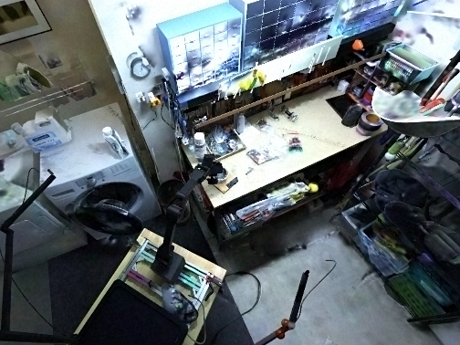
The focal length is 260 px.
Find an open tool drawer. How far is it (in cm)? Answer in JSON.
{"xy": [244, 203], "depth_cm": 185.9}
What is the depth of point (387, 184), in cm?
177.4
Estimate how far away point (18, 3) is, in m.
1.684
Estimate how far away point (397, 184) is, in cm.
171.6
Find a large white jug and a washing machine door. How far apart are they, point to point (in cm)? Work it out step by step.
Large white jug: at (47, 126), depth ≈ 185.3 cm
Washing machine door: at (109, 216), depth ≈ 188.7 cm
Gap across the image ≈ 78.6 cm
Depth gap = 188.7 - 185.3 = 3.4 cm
Total distance = √(gap across the image² + depth gap²) = √(78.6² + 3.4²) = 78.7 cm
